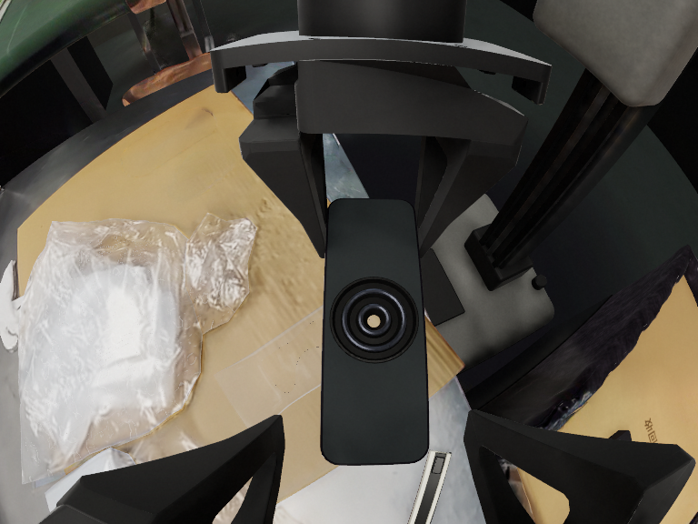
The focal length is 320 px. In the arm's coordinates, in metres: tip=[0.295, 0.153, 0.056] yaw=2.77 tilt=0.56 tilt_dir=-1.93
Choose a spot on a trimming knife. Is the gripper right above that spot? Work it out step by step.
Trimming knife: at (432, 468)
Where the gripper would land: (373, 427)
Offset right in the picture ≈ 0.060 m
Offset up in the picture ≈ -0.054 m
Picture right, in the arm's axes = (cos(yaw), sin(yaw)) = (cos(2.77), sin(2.77)) = (-0.932, 0.363)
Picture up, in the arm's axes = (-sin(yaw), cos(yaw)) = (-0.363, -0.932)
Move = offset right * picture right + offset up * picture up = 0.060 * (-0.932, 0.363) + (-0.054) * (-0.363, -0.932) = (-0.036, 0.072) m
Goal = tip + move = (0.295, 0.153) + (-0.036, 0.072) = (0.259, 0.225) m
Length of the move = sqrt((-0.036)^2 + 0.072^2) = 0.080 m
Lined up (within 0.02 m)? 0.080 >= 0.02, so no
